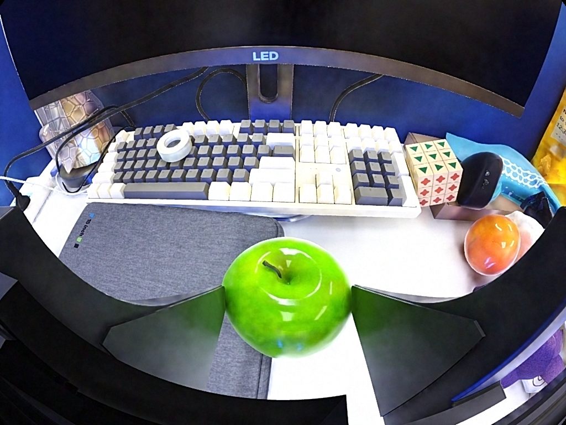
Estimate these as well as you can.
What is the range offset of the black plug at pixel column 19, row 202 behind the surface at column 485, row 247 (cm)? No need to be exact.
3
What is the range offset of the surface at column 467, row 250 behind the surface at column 409, row 66 (cm)? No need to be exact.
7
What is the range offset of the surface at column 136, row 87 behind the green apple at pixel column 303, row 301 (cm)? No need to be exact.
22
What is the range offset of the white ring at pixel column 178, row 138 behind the small puzzle cube at pixel column 428, row 160 (cm)? No need to be exact.
4
